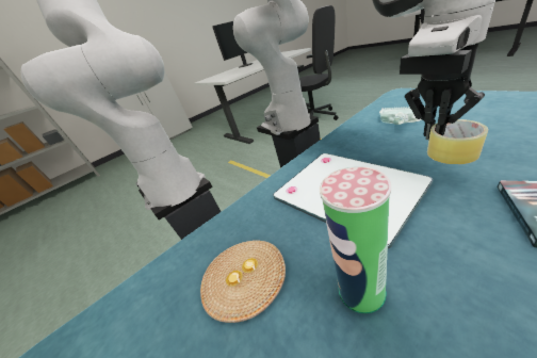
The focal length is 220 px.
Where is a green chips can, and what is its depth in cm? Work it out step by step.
Position in the image: (356, 277)
Edge pixels: (332, 257), (386, 254)
Span in pixels = √((386 − 332)² + (257 − 254)²) = 54 px
True span ≈ 6.2 cm
Depth = focal length × true span / span in pixels = 220 × 6.2 / 54 = 25.3 cm
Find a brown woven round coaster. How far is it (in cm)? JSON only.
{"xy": [247, 300], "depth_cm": 36.3}
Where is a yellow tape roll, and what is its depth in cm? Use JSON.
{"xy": [451, 147], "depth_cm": 41.8}
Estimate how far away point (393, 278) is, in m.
0.348
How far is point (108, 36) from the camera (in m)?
0.452
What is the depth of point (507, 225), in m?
0.377
